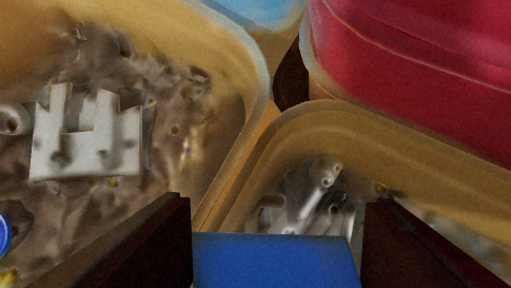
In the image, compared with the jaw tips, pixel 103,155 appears higher.
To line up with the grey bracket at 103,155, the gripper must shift left.
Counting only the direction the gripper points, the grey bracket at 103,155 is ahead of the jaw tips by 78 millimeters.
